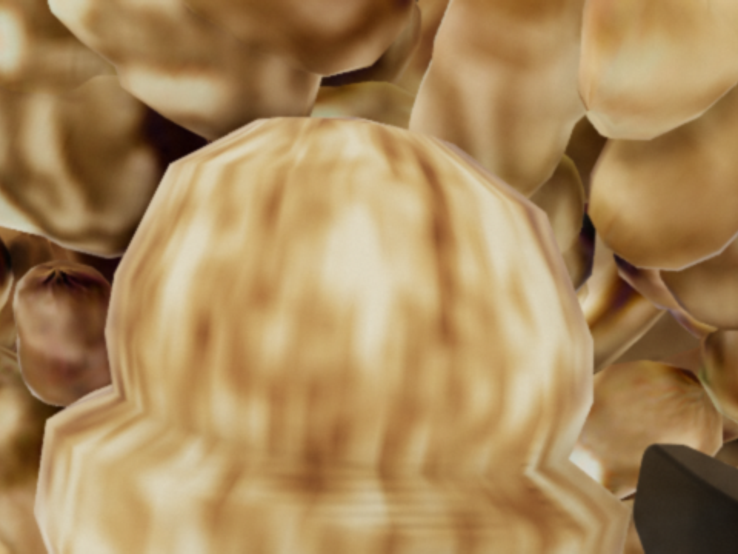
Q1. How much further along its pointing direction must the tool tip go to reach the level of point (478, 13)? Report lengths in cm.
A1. 1.0 cm

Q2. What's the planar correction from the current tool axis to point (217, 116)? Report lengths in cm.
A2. 1.2 cm to the left; 3.9 cm up

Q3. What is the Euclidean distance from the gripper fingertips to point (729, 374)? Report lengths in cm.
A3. 7.4 cm

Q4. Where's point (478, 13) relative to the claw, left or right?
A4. right

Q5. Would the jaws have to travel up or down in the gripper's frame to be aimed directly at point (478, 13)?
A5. up

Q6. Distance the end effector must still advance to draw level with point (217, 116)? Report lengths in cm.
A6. 2.0 cm

